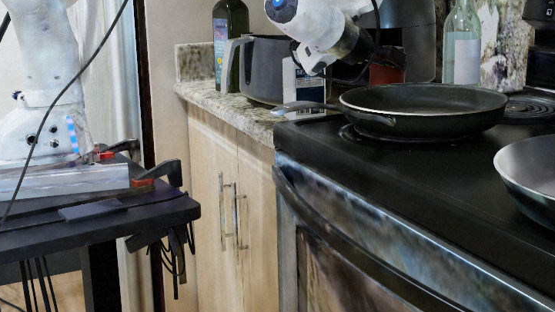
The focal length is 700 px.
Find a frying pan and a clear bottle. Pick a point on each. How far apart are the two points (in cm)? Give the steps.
Frying pan: at (479, 107), depth ≈ 120.8 cm
Clear bottle: at (463, 68), depth ≈ 139.9 cm
Offset across the image ≈ 8.6 cm
Depth offset = 139.9 - 120.8 = 19.1 cm
Straight-line distance = √(offset across the image² + depth offset²) = √(8.6² + 19.1²) = 20.9 cm
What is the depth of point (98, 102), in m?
2.225
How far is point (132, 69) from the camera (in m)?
1.948
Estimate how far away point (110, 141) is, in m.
2.109
